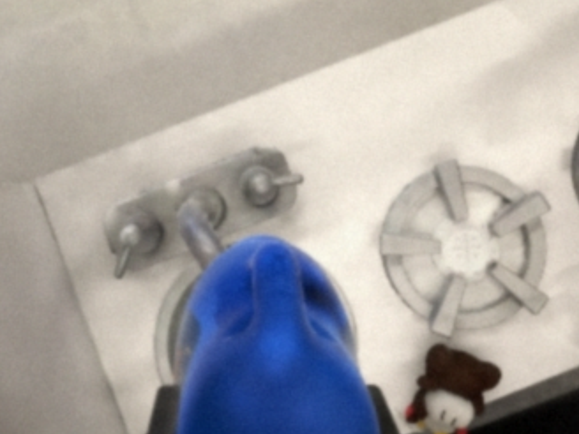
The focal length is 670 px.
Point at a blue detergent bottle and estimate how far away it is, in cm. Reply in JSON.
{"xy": [267, 353], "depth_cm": 13.3}
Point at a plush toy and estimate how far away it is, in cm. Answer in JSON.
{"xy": [438, 396], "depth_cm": 51.0}
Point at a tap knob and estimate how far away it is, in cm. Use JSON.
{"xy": [138, 228], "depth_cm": 48.9}
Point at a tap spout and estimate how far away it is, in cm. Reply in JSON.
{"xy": [200, 226], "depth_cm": 40.1}
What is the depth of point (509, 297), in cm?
53.7
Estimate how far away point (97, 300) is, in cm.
54.8
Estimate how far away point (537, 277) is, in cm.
53.8
